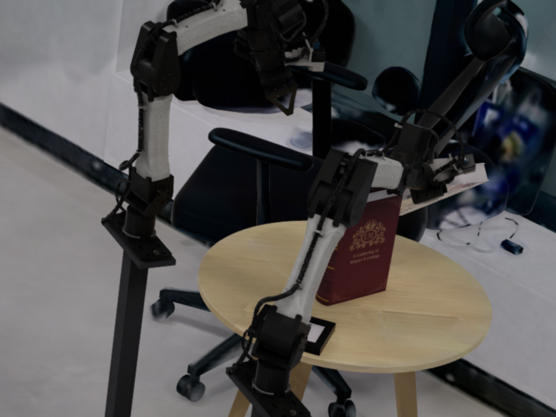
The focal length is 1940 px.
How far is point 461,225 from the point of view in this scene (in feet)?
16.657

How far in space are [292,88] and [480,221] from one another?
124.1 cm

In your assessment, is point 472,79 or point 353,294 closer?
point 353,294

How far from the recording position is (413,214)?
480.7 centimetres

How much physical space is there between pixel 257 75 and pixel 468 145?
650 millimetres

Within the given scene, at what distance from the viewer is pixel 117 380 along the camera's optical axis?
4.177 m

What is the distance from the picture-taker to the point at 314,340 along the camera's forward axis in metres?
3.787

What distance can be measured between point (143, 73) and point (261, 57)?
0.919 feet

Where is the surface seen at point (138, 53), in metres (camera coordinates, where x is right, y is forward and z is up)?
(-0.274, 3.821, 0.305)

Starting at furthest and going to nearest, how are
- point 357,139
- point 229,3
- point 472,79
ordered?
1. point 357,139
2. point 472,79
3. point 229,3

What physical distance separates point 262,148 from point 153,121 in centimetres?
69.7

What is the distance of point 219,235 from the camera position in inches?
187.90

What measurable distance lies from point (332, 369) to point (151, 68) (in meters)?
1.319

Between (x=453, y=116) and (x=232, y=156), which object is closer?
(x=453, y=116)

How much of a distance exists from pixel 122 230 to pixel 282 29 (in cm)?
53.3

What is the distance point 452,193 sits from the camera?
162.49 inches

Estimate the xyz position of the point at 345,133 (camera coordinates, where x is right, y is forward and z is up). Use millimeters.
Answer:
(188, 5452, 209)

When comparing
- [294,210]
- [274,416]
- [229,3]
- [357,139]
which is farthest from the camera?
[357,139]

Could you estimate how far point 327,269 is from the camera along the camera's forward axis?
3911 mm

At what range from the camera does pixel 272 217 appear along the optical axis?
15.218 ft

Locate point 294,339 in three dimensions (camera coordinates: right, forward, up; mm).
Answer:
(31, 3507, -236)

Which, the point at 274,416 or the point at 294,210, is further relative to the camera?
the point at 294,210

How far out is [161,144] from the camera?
3.955 m
